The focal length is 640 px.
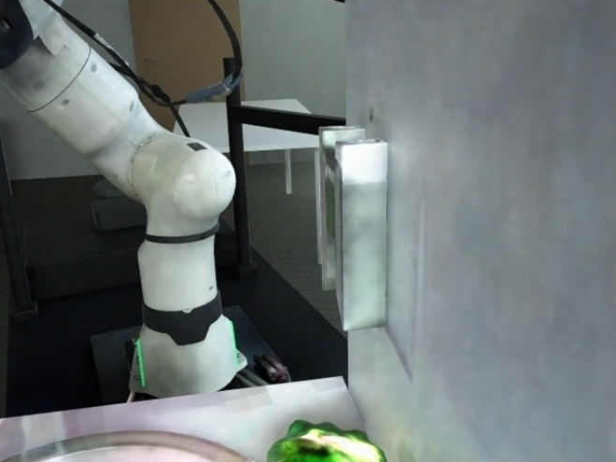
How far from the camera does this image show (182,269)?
90.5 cm

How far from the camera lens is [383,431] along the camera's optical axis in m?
0.276

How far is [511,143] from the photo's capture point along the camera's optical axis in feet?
0.463

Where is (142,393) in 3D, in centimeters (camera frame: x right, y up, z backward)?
(-26.0, -25.5, -100.2)

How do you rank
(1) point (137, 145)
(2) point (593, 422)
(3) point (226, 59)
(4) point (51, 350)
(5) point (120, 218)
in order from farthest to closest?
1. (5) point (120, 218)
2. (3) point (226, 59)
3. (4) point (51, 350)
4. (1) point (137, 145)
5. (2) point (593, 422)

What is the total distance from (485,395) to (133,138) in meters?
0.790

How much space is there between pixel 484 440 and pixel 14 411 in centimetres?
104.8

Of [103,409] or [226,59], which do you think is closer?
[103,409]

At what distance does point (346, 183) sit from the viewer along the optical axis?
23.6 centimetres

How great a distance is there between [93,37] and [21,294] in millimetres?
902

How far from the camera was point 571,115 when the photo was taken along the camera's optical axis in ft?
0.386

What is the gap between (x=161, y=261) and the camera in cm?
89.9

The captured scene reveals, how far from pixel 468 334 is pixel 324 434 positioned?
0.099m

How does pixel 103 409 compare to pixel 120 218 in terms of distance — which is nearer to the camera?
pixel 103 409

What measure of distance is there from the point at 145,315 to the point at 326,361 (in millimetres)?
357

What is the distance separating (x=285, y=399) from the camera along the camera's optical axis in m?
0.335

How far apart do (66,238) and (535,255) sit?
1.571 meters

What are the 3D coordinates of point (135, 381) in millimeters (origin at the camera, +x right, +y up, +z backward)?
(-268, -234, -994)

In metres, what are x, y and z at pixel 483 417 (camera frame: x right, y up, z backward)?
(0.047, -0.050, -0.169)

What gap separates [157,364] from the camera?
3.140 ft

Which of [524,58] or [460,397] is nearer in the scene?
[524,58]

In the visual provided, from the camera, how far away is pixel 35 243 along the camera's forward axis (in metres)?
1.547

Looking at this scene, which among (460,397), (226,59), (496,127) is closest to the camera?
(496,127)
